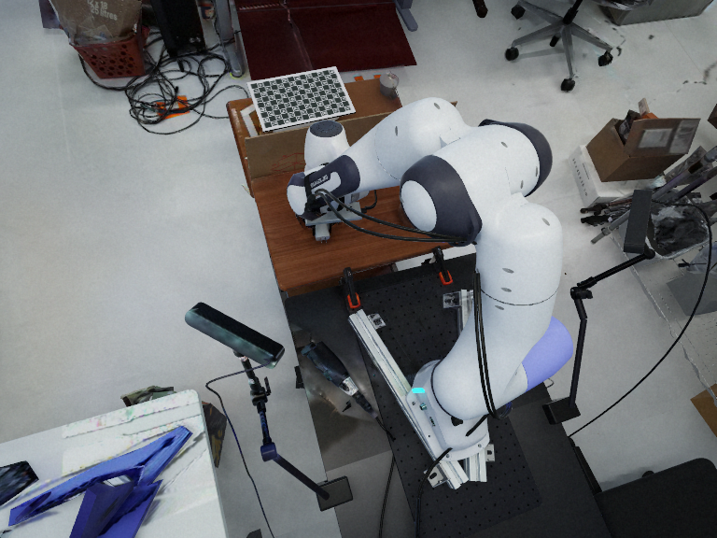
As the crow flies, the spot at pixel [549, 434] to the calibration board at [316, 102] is 1163 mm.
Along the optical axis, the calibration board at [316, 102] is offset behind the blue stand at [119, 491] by 599 mm.
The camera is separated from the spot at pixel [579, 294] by 1075 mm.
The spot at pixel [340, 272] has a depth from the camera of 1157 mm.
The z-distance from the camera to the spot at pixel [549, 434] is 1082 mm.
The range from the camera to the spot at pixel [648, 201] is 898 mm.
